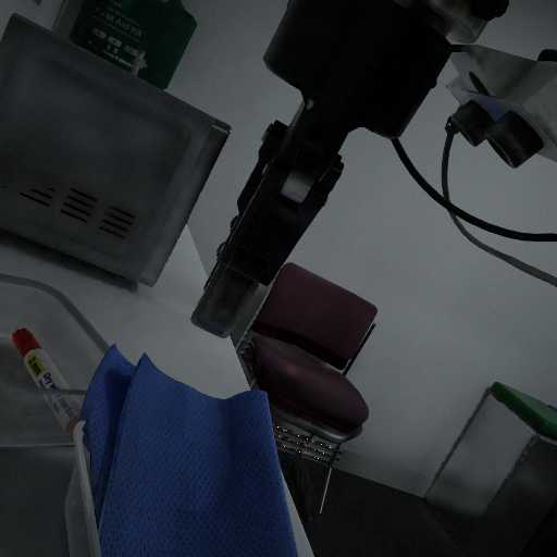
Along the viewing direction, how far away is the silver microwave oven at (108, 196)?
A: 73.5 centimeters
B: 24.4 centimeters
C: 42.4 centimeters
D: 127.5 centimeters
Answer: A
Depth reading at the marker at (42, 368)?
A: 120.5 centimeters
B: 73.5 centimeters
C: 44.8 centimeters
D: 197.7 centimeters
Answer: C
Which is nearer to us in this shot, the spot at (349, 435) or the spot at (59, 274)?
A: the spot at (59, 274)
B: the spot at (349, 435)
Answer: A
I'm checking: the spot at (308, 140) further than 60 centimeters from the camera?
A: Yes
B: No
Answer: B
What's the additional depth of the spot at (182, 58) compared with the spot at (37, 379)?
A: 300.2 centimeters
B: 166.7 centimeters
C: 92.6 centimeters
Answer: B
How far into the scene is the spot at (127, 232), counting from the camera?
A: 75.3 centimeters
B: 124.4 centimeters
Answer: A
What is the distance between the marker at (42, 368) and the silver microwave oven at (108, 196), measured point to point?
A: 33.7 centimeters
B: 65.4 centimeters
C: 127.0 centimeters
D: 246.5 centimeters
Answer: A
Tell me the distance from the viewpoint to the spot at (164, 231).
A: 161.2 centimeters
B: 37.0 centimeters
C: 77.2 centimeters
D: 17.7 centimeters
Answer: C
